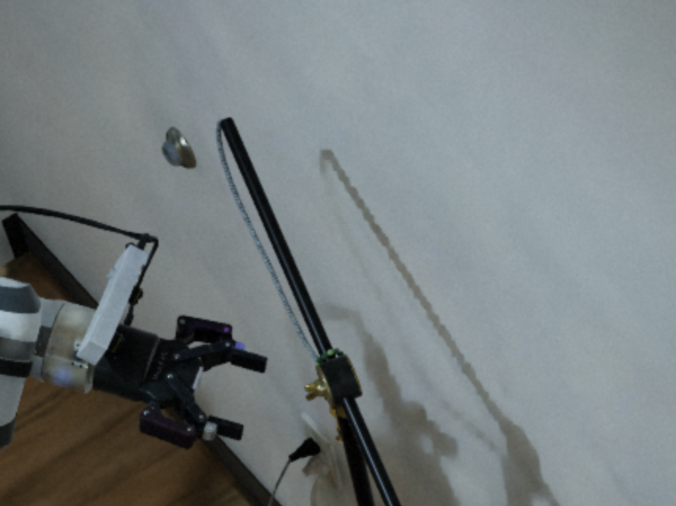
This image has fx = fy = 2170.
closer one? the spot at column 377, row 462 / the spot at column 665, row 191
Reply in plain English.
Should be the spot at column 665, row 191.
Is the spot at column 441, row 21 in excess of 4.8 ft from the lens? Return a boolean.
true
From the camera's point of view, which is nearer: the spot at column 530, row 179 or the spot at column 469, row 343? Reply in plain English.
The spot at column 530, row 179 is nearer the lens.
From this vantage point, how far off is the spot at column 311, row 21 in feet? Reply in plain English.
Looks like 7.5 ft.
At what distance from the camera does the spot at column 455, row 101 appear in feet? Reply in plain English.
The depth is 6.8 ft.
